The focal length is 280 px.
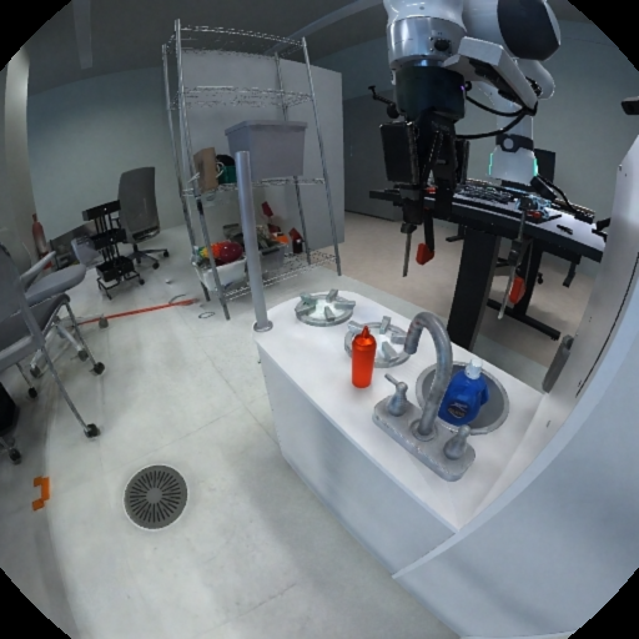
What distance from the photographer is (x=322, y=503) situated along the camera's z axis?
64.5 centimetres

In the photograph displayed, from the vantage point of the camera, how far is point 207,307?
163.9cm

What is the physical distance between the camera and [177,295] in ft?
5.99

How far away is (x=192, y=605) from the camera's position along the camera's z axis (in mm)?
359

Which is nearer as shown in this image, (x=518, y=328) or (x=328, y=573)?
(x=328, y=573)

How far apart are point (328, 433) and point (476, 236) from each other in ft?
1.80

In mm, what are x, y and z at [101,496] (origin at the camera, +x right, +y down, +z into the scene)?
(-703, 570, 572)

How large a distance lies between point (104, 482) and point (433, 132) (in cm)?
117.5

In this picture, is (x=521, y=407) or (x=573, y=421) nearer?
(x=573, y=421)

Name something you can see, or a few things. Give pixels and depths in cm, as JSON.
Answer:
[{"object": "tap knob", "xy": [457, 452], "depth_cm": 27.5}, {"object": "red sauce bottle", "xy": [367, 345], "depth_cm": 38.2}, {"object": "tap spout", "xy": [444, 363], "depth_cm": 26.4}]

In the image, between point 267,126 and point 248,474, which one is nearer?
point 248,474

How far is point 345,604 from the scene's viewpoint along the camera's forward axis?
0.39 metres

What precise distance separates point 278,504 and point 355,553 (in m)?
0.25

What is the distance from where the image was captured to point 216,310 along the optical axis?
5.271 ft

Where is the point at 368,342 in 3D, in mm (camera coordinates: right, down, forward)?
(69, 32, 384)

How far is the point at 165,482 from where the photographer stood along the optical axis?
2.187 feet

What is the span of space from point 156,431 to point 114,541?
443mm

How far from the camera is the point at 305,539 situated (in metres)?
0.55
